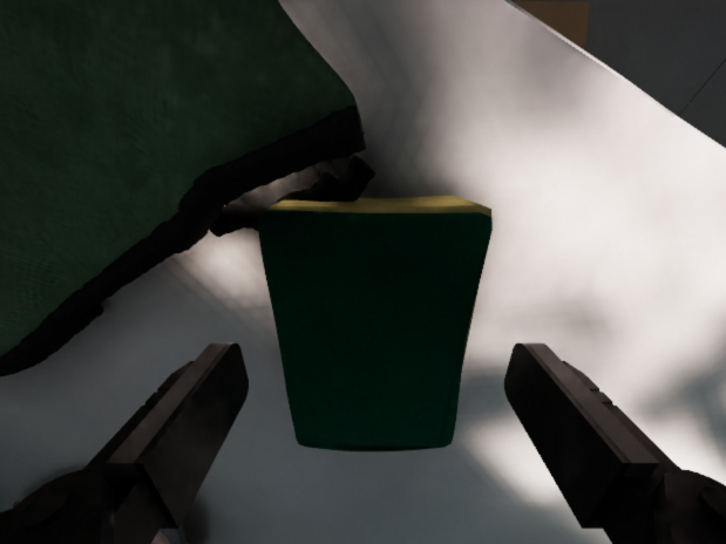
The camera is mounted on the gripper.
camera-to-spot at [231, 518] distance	0.190 m.
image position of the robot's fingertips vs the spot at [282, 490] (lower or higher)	Higher.
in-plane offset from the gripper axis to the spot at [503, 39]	Right: 0.038 m / up: 0.093 m.
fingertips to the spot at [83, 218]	0.106 m.
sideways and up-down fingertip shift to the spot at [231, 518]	Left: 0.101 m / down: 0.174 m.
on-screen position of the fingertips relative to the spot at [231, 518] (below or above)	Above.
